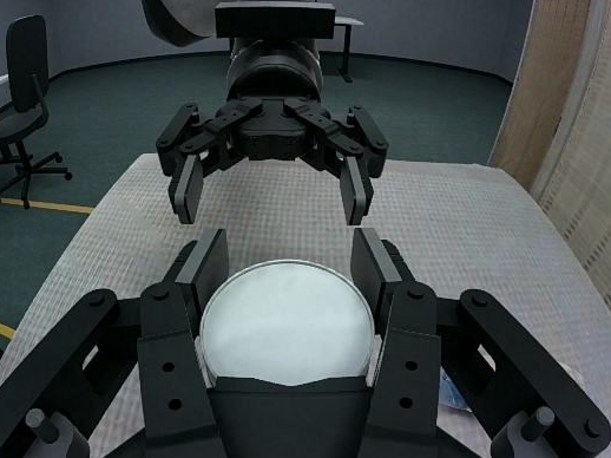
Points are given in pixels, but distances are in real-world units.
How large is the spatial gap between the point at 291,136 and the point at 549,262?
15.16 inches

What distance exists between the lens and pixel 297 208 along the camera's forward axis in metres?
0.418

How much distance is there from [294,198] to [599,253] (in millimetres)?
492

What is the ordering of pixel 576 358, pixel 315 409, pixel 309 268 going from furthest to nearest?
pixel 576 358 → pixel 309 268 → pixel 315 409

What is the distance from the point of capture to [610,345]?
0.830 feet

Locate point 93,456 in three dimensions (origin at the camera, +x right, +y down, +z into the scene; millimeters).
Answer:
(-156, 176, 171)

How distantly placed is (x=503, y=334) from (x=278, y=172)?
43.5 centimetres

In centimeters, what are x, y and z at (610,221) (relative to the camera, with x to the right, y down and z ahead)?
(46.7, -0.3, 35.1)

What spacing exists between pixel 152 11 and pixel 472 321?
0.347 metres

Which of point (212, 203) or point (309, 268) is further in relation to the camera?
point (212, 203)

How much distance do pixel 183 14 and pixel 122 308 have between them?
0.297 meters

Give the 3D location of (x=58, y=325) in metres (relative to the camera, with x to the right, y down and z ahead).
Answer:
(-0.063, 0.026, 0.066)

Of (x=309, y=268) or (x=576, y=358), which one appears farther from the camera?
(x=576, y=358)

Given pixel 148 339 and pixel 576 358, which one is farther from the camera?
pixel 576 358

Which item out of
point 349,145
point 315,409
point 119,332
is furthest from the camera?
point 349,145

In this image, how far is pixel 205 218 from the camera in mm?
391

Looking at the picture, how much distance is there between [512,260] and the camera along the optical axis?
0.360m

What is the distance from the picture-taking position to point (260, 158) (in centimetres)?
21.4

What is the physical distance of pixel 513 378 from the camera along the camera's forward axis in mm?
61

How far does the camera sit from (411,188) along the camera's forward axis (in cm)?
46.9

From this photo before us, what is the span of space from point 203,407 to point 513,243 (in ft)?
1.472

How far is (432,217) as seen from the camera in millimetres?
418

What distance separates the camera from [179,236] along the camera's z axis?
0.364 metres
